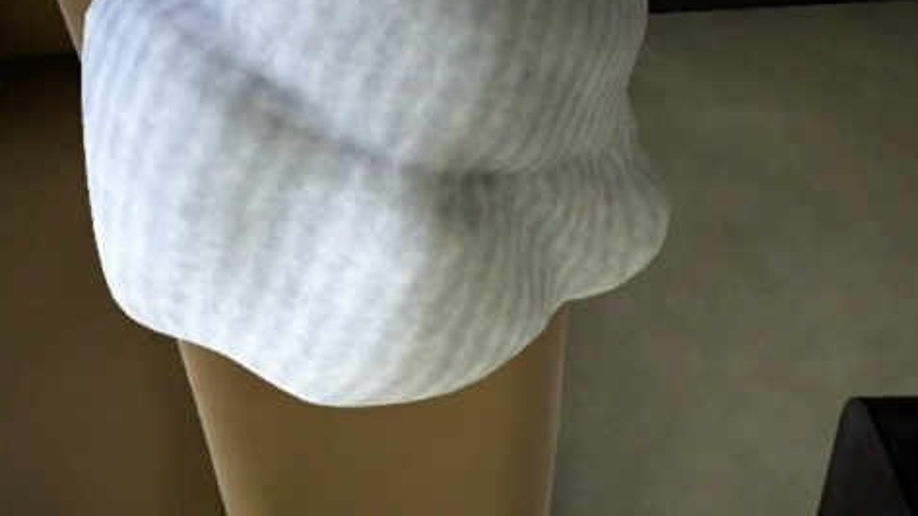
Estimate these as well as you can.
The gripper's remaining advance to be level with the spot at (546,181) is 2.2 inches.
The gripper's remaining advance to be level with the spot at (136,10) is 2.1 inches.
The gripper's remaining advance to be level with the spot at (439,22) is 1.7 inches.
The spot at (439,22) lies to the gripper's right.
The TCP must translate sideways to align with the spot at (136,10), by 0.9 inches to the left.
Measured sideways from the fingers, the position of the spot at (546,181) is 1.1 inches to the right.
